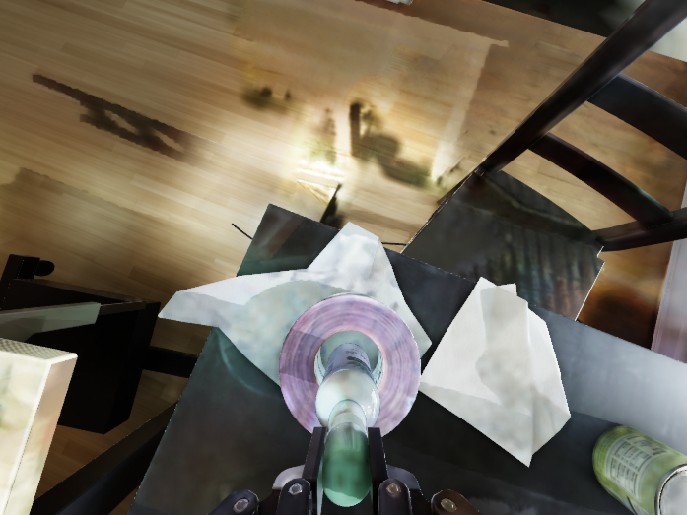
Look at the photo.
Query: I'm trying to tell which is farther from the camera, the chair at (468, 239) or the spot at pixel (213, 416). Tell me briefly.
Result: The chair at (468, 239), by depth.
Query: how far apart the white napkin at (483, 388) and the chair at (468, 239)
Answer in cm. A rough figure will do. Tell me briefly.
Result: ~41 centimeters
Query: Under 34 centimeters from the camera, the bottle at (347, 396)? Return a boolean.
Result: True
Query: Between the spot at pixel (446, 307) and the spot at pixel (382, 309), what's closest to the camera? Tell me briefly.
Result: The spot at pixel (382, 309) is closest.
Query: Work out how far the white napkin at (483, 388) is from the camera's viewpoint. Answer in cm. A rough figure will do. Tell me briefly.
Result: The white napkin at (483, 388) sits about 28 centimeters away.
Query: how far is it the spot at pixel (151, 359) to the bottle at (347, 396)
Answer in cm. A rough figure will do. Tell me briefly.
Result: Just about 110 centimeters.
